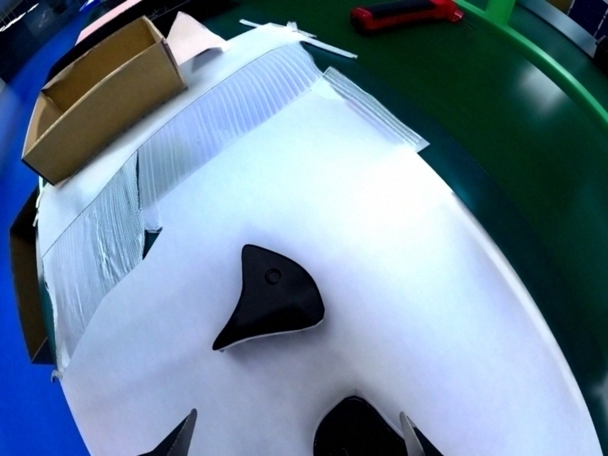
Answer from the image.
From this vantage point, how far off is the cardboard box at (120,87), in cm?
The cardboard box at (120,87) sits about 21.0 cm away.
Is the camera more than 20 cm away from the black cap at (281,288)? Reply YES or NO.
NO
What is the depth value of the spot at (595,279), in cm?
Depth: 15.3 cm.
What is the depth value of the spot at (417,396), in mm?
135 mm or so.
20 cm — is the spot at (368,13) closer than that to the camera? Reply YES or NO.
NO
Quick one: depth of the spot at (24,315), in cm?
I'd estimate 34.0 cm.
